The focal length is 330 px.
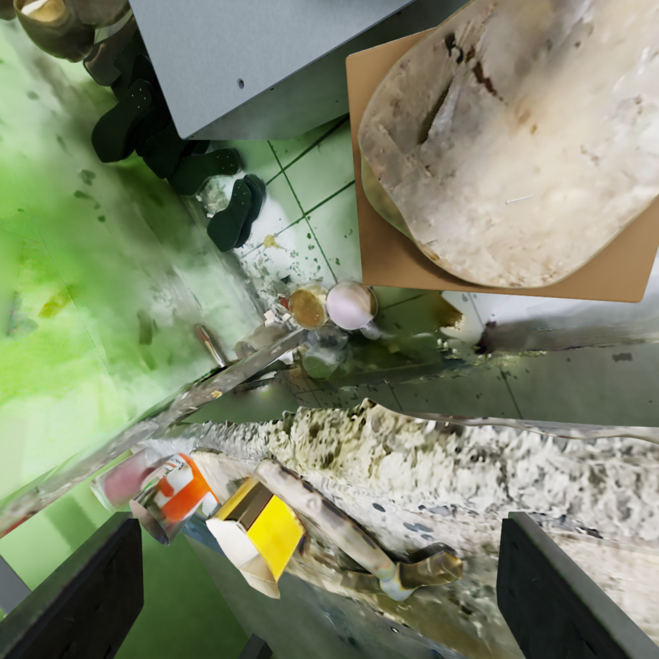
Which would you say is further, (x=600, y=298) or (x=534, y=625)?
(x=600, y=298)

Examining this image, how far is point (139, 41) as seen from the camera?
0.784 m

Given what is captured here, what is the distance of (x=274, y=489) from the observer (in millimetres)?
308

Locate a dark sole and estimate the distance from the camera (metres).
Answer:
(117, 133), 0.808 metres

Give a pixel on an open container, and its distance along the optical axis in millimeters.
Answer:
(252, 538), 330 millimeters

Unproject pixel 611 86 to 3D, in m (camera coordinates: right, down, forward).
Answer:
(0.161, -0.139, 0.191)

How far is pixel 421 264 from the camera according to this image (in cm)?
34.8

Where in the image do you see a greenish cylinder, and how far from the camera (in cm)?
(317, 356), 89.3 cm

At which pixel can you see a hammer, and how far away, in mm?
(436,567), 255 mm

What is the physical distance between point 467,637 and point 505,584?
1.079ft

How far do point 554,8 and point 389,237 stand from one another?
0.639 ft

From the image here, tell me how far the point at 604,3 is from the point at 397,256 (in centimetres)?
21.6

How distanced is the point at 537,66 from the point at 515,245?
108 millimetres

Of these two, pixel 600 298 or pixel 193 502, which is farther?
pixel 193 502

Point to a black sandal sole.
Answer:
[224, 230]

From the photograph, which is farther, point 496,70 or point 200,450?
point 200,450

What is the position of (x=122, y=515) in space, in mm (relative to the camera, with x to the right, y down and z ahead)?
(-50, 45, 80)

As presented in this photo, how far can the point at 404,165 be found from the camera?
264 mm

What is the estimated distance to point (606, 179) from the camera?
209mm

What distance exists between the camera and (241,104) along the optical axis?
0.432 meters

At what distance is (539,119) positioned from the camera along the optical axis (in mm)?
212

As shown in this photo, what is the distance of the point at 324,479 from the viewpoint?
314 mm
